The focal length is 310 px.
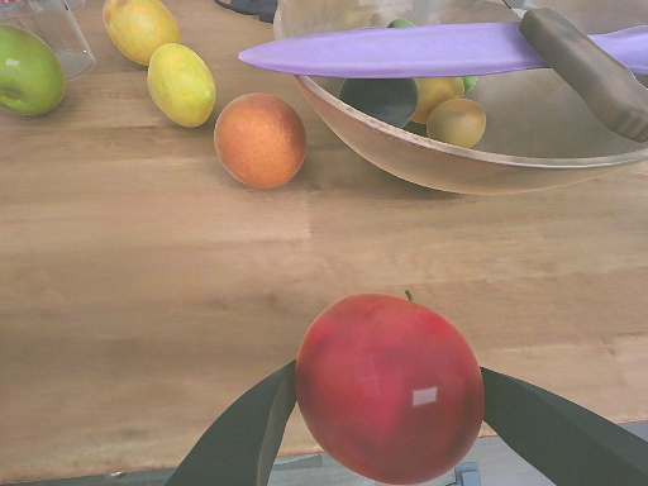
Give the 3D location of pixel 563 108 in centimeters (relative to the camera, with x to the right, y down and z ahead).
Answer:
(23.0, -12.9, 30.1)

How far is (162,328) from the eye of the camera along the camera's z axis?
0.223 meters

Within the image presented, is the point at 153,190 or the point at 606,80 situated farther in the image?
the point at 153,190

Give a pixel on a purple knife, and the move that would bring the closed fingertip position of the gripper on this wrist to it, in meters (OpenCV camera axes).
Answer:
(442, 49), offset (0.053, -0.193, 0.061)

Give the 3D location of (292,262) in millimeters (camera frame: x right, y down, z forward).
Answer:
(-25, 16, 254)

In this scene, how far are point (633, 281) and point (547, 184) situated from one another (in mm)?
147

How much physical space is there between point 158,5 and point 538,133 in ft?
1.435

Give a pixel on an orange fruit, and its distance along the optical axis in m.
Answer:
[261,134], 0.236 m

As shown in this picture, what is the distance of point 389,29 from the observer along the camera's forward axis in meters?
0.227

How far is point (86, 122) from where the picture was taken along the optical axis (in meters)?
0.347

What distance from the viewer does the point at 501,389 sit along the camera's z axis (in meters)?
0.121

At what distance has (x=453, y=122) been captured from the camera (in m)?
0.281

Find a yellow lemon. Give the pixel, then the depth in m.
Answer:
[175, 96], 0.295 m

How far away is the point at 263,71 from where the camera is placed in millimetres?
408

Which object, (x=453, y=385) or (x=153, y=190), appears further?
(x=153, y=190)

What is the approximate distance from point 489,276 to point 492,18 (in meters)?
0.293

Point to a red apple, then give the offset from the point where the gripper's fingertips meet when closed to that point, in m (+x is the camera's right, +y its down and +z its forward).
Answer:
(399, 395), offset (-0.002, -0.014, -0.048)

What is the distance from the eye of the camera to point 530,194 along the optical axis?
298 millimetres

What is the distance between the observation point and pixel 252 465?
0.070 m

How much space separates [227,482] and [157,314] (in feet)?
0.637

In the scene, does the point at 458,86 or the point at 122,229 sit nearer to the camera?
the point at 122,229
